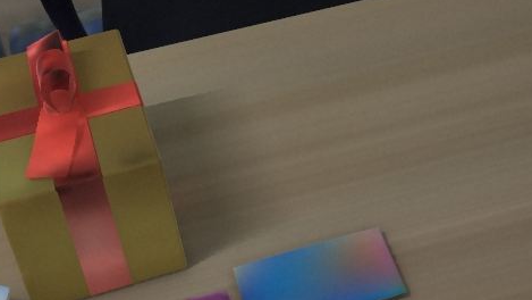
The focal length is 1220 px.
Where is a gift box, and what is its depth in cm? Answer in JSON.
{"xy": [101, 214], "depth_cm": 98.6}
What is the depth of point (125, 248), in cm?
101.6
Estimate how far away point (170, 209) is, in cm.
100.7
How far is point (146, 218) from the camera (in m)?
1.00
